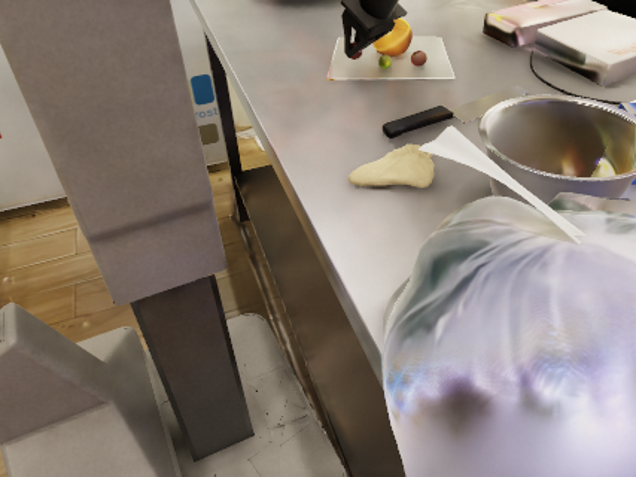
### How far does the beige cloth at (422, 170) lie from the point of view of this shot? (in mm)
693 millimetres

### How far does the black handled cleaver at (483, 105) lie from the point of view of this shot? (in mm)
845 millimetres

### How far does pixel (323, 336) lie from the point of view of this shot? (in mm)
1286 millimetres

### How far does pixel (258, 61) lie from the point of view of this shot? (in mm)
1030 millimetres

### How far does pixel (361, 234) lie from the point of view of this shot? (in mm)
624 millimetres

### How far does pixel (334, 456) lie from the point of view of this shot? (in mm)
1012 millimetres

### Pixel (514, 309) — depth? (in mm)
335 millimetres

